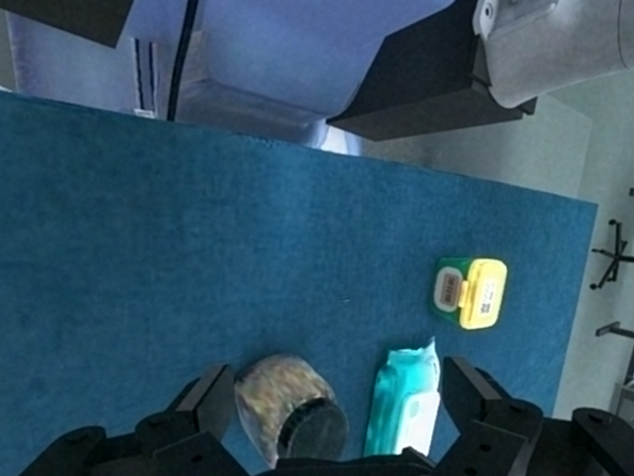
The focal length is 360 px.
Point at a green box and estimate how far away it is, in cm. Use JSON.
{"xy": [479, 285], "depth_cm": 44.1}
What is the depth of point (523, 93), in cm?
47.2
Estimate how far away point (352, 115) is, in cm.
64.8
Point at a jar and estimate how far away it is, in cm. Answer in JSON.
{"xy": [260, 405], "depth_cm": 30.0}
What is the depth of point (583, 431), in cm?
9.0
